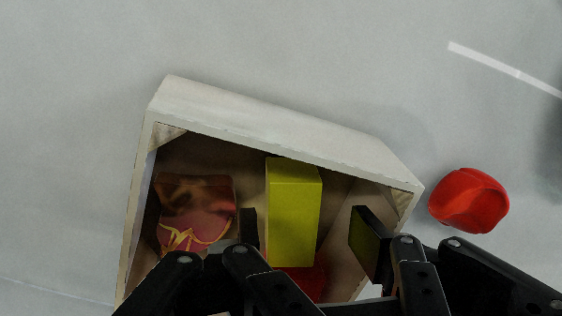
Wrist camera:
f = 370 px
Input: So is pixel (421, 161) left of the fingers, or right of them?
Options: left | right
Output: right
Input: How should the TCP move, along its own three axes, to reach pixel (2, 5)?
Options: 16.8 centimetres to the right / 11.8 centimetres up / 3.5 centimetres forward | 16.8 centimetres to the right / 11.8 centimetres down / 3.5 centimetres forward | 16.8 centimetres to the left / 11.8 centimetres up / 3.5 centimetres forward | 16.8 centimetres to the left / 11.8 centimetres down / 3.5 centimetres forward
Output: 16.8 centimetres to the left / 11.8 centimetres up / 3.5 centimetres forward
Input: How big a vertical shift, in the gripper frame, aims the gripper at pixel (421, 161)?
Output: 1.4 centimetres up.
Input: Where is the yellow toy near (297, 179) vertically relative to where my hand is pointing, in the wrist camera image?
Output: 1.4 centimetres up.
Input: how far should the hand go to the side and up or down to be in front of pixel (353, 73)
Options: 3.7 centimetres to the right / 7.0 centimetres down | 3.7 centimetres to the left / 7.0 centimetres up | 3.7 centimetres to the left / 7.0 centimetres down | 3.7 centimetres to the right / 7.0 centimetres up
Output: 3.7 centimetres to the right / 7.0 centimetres up
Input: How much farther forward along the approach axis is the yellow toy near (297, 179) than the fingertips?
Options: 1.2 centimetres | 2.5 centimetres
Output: 2.5 centimetres
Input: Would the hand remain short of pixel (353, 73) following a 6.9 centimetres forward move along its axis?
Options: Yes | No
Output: No
